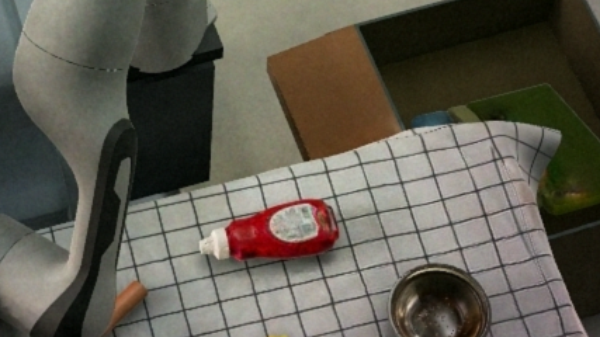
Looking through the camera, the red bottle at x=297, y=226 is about one hundred ninety-five centimetres away.
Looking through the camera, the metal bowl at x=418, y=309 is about one hundred ninety-six centimetres away.
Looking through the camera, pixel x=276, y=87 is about two hundred fifty-five centimetres away.
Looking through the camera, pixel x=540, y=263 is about two hundred one centimetres away.
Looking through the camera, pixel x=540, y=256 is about two hundred one centimetres away.
